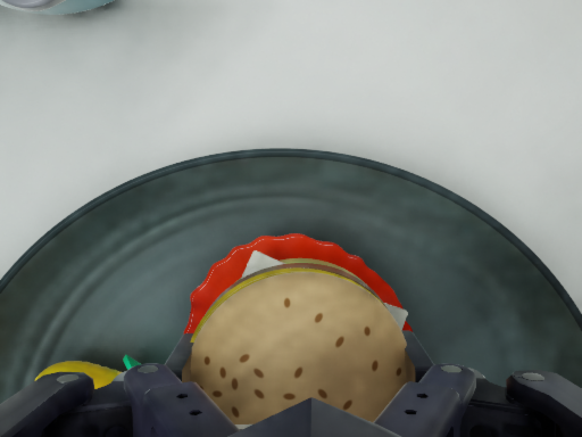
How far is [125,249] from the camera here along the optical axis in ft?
0.753

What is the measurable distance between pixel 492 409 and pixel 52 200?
0.593 ft

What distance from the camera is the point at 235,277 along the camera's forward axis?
20.9cm

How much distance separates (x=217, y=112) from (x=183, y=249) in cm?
5.6

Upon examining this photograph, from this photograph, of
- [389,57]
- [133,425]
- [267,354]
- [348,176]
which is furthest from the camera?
[389,57]

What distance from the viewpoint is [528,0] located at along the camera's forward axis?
0.231m

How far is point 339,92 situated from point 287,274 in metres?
0.092

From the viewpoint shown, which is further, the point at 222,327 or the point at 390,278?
the point at 390,278

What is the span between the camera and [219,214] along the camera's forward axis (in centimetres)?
23.0

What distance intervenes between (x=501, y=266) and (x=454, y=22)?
9.7cm

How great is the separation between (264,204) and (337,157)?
43mm

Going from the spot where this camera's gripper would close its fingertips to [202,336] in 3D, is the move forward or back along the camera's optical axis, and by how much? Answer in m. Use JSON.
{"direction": "back", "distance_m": 0.030}

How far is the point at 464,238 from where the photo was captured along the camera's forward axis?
22.1 centimetres

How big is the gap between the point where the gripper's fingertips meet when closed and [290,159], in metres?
0.067

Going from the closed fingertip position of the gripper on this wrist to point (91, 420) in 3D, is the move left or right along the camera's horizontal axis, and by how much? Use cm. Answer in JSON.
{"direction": "left", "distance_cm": 4.9}

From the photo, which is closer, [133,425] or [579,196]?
[133,425]

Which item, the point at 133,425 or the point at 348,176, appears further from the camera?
the point at 348,176

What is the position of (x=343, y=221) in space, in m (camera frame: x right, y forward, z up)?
(0.021, 0.232, -0.001)

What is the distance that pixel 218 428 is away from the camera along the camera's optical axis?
0.107 meters

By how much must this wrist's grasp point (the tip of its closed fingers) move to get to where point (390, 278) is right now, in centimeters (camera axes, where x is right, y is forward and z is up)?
(3.7, 3.6, 2.3)

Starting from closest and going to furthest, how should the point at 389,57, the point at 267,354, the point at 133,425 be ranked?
the point at 133,425 → the point at 267,354 → the point at 389,57

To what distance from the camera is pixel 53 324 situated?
0.232m

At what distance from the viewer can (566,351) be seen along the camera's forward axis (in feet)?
0.721

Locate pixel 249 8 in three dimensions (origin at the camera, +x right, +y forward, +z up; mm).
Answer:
(-16, 230, 82)

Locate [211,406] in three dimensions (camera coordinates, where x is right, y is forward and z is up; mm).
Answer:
(-16, 116, -37)

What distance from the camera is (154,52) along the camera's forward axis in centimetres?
23.1

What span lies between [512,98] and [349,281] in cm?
11.4
